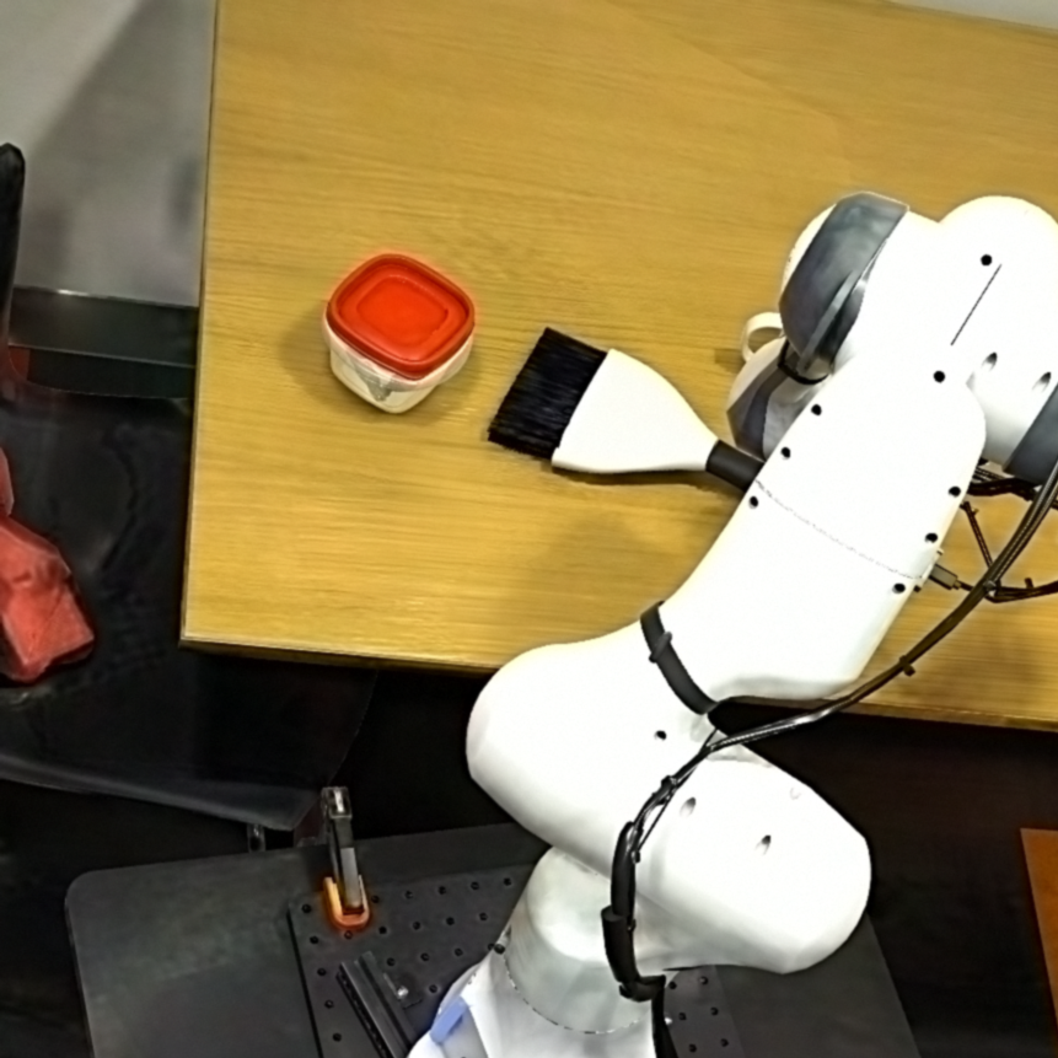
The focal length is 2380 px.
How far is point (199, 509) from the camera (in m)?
1.96
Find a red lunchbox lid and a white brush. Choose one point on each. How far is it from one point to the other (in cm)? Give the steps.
Red lunchbox lid: at (409, 344), depth ≈ 200.9 cm
White brush: at (607, 428), depth ≈ 207.9 cm
Gap across the image ≈ 17.9 cm
Depth gap = 207.9 - 200.9 = 7.0 cm
Total distance = √(gap across the image² + depth gap²) = √(17.9² + 7.0²) = 19.2 cm
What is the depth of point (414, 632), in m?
1.95
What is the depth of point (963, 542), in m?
2.16
